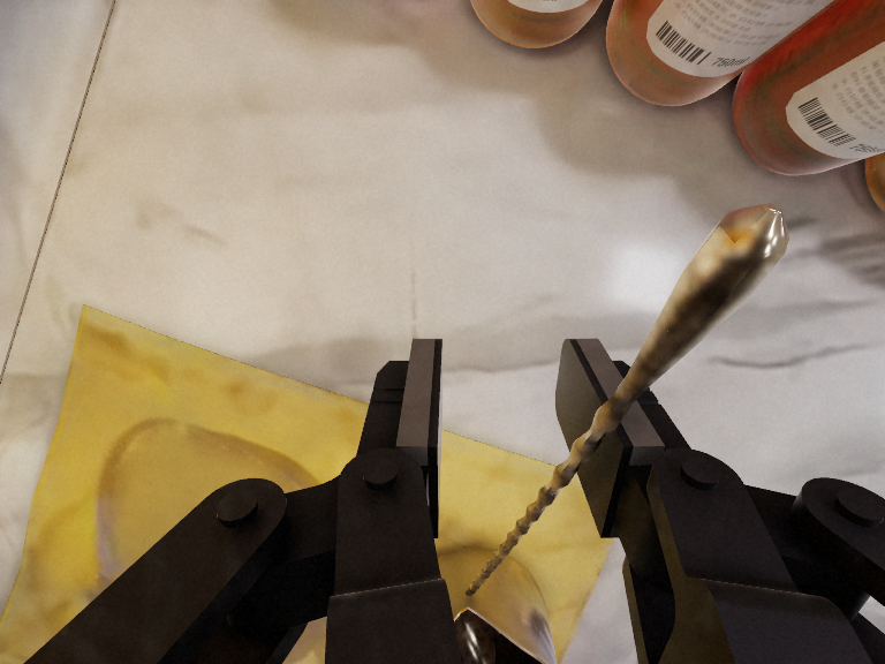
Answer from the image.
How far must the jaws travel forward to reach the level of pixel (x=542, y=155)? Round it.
17 cm

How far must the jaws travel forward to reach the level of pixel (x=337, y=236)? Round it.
15 cm

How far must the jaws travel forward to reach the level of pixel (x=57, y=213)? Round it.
16 cm

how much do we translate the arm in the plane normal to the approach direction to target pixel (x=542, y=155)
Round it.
4 cm to the right, 2 cm up

